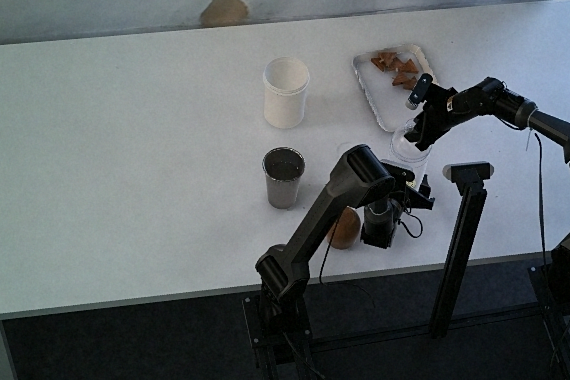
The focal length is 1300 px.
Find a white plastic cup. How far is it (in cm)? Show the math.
Location: (288, 113)
Edges: (286, 56), (286, 129)
Apparent size = 129 - 56 = 73 px
Physical size ~ 16.7 cm
Depth = focal length * physical size / apparent size = 1300 * 16.7 / 73 = 297.4 cm
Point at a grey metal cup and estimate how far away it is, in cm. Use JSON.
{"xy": [285, 174], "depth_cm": 275.6}
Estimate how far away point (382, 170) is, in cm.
238.0
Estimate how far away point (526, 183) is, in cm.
289.5
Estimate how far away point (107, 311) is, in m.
3.450
